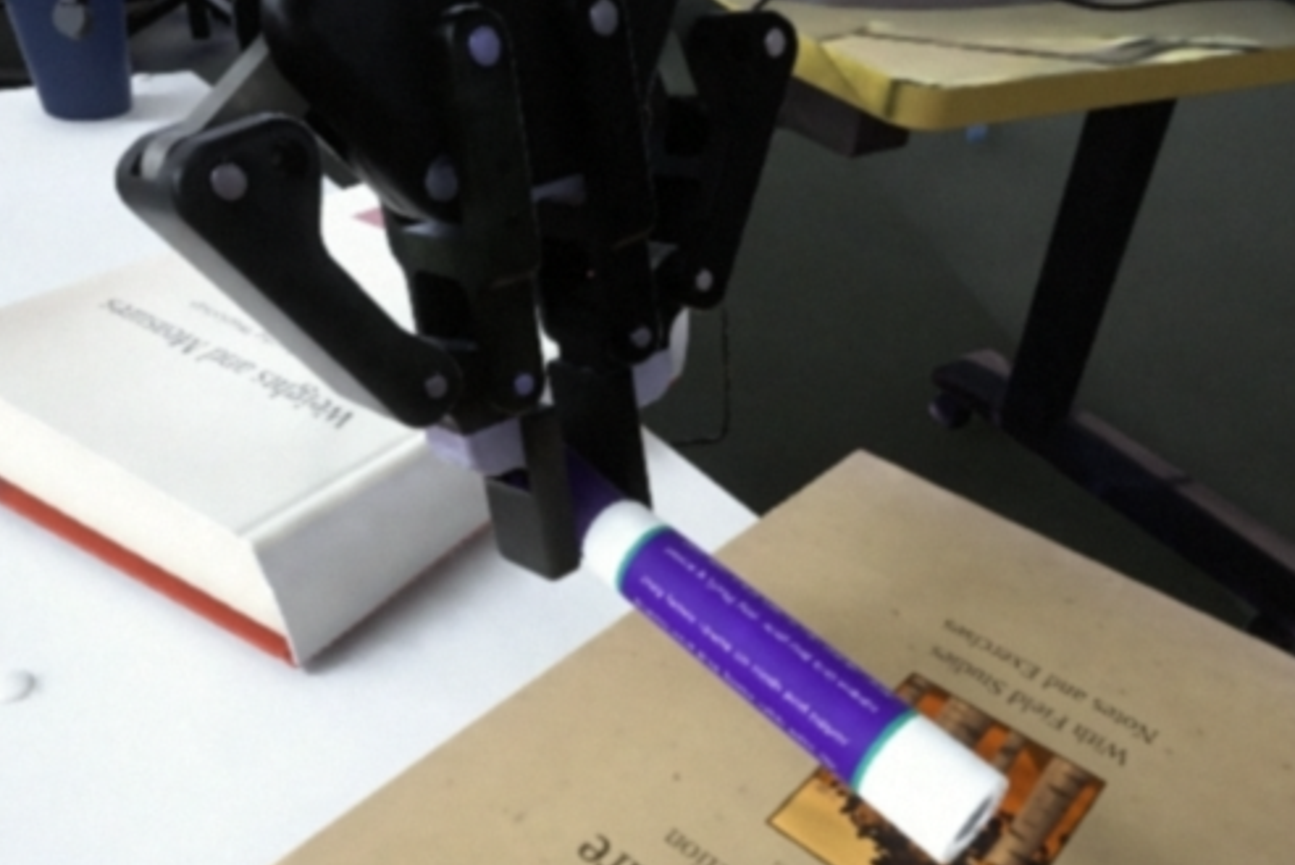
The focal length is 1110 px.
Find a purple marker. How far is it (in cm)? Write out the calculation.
Location: (728, 642)
Edge pixels: (588, 531), (982, 827)
Apparent size = sqrt((982 - 588)^2 + (827 - 531)^2) = 493 px
Physical size ≈ 9.2 cm
Distance = focal length * physical size / apparent size = 1110 * 9.2 / 493 = 20.7 cm
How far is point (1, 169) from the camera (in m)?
0.665
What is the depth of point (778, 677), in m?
0.200
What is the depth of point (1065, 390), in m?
1.500
